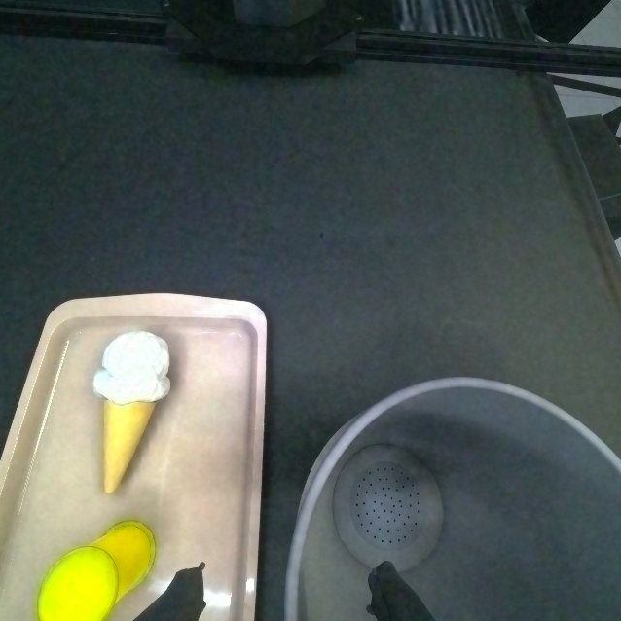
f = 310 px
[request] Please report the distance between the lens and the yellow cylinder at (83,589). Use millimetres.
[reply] The yellow cylinder at (83,589) sits about 130 millimetres away.
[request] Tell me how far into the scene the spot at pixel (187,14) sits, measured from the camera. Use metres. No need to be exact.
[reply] About 0.30 metres from the camera.
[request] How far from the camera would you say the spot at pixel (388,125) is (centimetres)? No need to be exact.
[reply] Approximately 31 centimetres.
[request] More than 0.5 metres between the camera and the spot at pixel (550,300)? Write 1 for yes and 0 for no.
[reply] 0
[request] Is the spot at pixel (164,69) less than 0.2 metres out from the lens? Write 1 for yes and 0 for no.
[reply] 0
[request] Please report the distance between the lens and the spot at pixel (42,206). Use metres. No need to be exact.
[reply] 0.25 metres, roughly.
